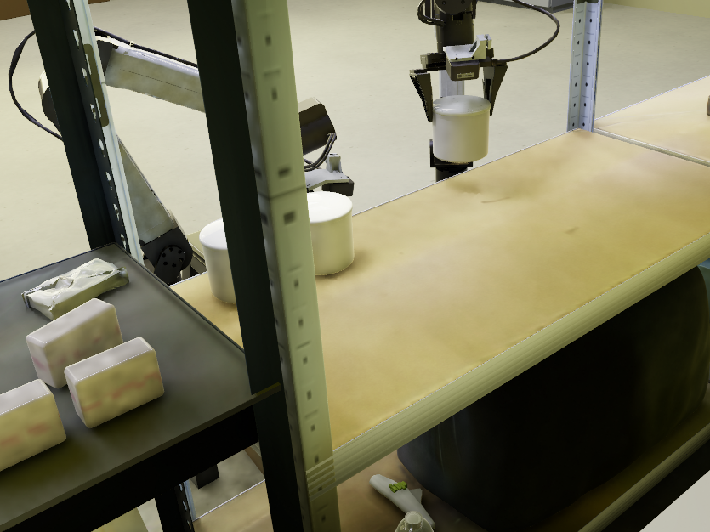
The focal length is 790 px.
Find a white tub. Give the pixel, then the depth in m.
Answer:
[453, 147], 1.195 m

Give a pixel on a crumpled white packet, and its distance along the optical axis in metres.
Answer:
(104, 276), 0.812 metres

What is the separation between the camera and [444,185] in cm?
126.4

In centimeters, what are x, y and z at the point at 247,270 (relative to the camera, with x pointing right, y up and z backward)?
(-8.2, -0.4, -60.2)

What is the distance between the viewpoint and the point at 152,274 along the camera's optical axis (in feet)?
2.76

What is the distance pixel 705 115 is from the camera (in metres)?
1.46

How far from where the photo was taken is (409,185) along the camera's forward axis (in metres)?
2.49

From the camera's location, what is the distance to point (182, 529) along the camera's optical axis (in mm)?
1146

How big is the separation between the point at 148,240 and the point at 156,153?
5.976 ft

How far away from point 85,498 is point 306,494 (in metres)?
0.22

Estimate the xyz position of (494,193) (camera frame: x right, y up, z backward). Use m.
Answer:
(0.219, 0.114, -1.226)

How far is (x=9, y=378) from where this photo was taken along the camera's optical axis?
696 mm

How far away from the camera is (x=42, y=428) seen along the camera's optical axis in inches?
23.62

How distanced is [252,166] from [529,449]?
0.70 meters

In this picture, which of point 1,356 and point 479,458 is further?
point 479,458

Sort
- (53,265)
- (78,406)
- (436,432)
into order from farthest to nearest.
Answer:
(436,432)
(53,265)
(78,406)

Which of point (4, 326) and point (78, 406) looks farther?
point (4, 326)

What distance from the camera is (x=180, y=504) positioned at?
1.11 meters

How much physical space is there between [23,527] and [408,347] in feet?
1.45
